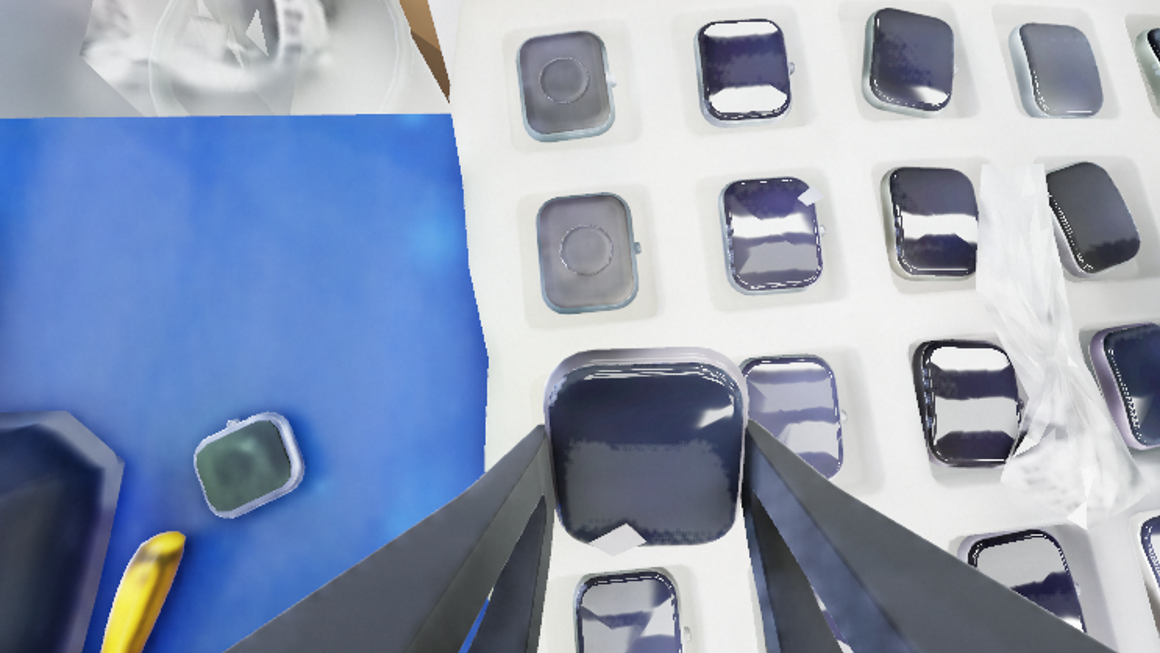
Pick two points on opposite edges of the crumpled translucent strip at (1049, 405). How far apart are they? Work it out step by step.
Real span ≈ 13.4 cm
Opposite edges: (980, 194), (1089, 528)
Span in pixels = √((1089 − 980)² + (528 − 194)²) = 351 px
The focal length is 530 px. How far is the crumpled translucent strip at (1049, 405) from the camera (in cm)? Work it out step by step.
Distance from the camera = focal length × real span ÷ span in pixels = 530 × 13.4 ÷ 351 = 20.2 cm
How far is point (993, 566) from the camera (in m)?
0.198
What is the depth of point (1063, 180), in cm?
23.3
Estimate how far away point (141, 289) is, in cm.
26.4
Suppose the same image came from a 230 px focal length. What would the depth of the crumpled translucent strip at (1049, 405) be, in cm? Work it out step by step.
Distance from the camera = focal length × real span ÷ span in pixels = 230 × 13.4 ÷ 351 = 8.8 cm
